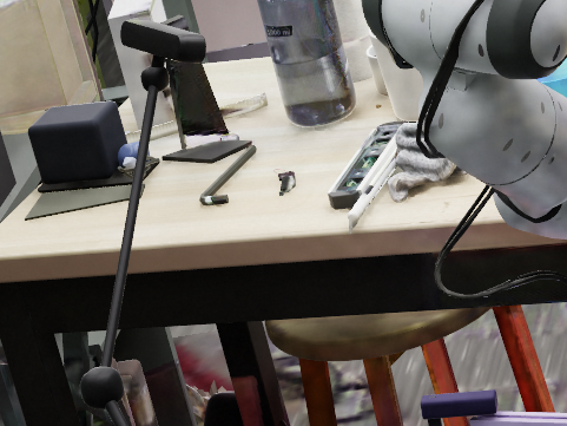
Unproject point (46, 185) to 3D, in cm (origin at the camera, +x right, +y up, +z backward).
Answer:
(-30.0, 3.4, -393.1)

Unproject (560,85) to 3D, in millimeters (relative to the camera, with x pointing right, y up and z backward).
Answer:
(329, 151, -3698)

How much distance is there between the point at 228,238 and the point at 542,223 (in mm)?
618

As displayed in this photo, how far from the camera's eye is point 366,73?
13.179 feet

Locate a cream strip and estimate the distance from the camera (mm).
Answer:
[250,102], 4007 mm

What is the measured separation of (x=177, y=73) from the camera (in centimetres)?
387.5

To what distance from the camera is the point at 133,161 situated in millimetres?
3805

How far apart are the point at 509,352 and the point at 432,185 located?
2.058ft

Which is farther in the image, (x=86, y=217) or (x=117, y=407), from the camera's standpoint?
(x=86, y=217)

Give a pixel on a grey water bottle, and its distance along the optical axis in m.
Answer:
(302, 80), 3.866 m

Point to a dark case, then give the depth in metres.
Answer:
[86,152], 3.884 metres

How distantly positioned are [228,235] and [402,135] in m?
0.236

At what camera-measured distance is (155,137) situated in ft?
13.123

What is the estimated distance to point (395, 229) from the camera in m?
3.533

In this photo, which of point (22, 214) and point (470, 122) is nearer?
point (470, 122)

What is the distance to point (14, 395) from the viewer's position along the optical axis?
4.345m

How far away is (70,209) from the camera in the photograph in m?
3.833

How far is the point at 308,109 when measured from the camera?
388.1cm

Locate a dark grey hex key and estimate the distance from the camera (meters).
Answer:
(216, 200), 3.728 meters

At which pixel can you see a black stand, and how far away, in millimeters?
(192, 86), 3886 millimeters

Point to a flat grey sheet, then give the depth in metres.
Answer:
(60, 200), 3.872 metres

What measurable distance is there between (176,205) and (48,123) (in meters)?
0.236
